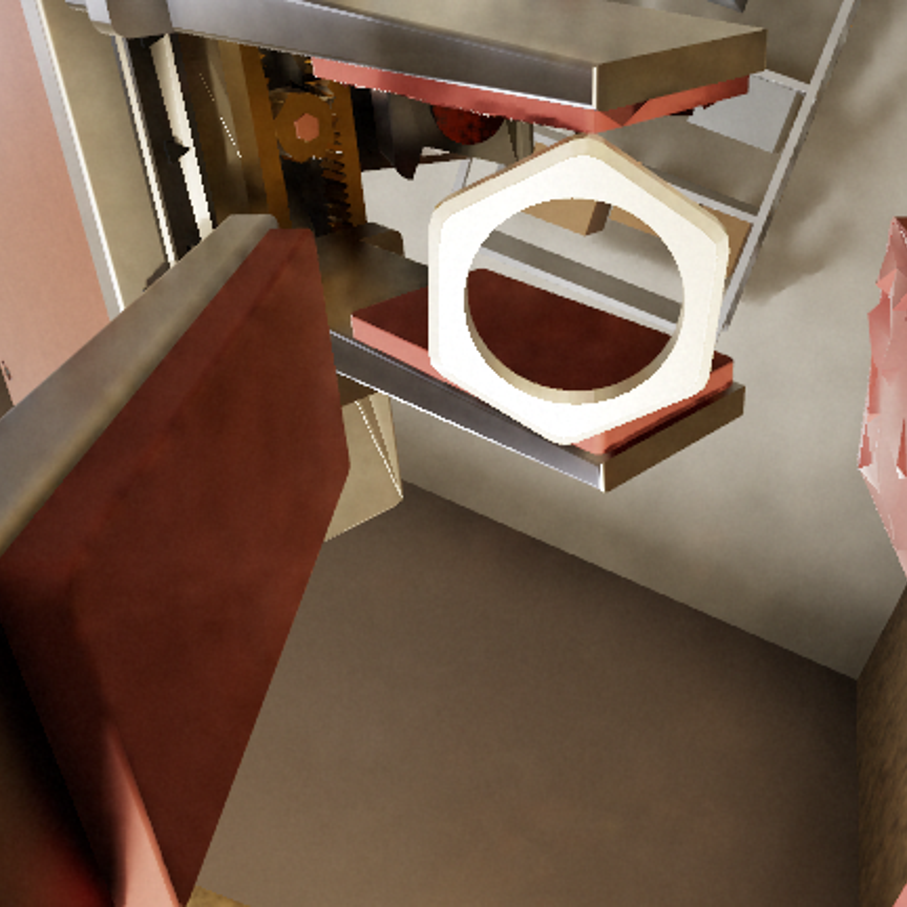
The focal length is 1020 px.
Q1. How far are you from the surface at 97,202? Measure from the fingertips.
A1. 9 cm

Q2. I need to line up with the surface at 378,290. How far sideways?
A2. 3 cm to the left

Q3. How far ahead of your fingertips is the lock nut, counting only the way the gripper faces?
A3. 1 cm

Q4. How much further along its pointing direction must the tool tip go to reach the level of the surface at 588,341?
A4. 3 cm

